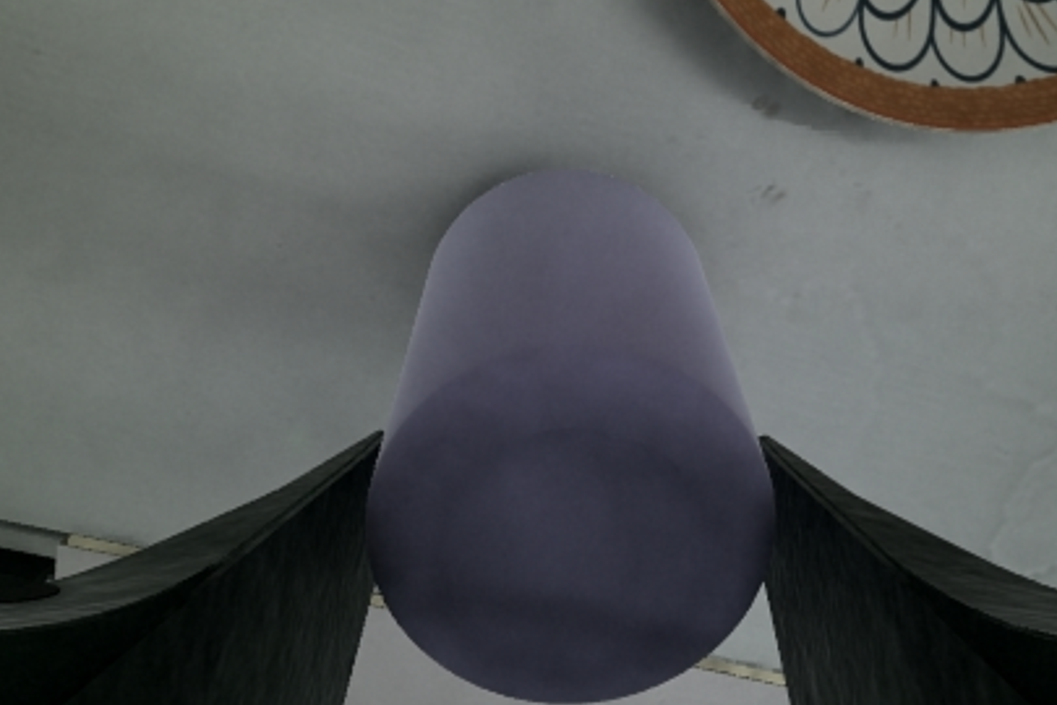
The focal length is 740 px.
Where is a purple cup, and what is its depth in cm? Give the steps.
Location: (632, 471)
Edges: (397, 391), (774, 495)
Span in pixels = √((774 − 397)² + (495 − 391)²) = 391 px
Physical span ≈ 5.9 cm
Distance from the camera = focal length × physical span ÷ span in pixels = 740 × 5.9 ÷ 391 = 11.2 cm
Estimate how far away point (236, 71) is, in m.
0.216
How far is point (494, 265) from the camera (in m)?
0.143
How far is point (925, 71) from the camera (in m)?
0.202
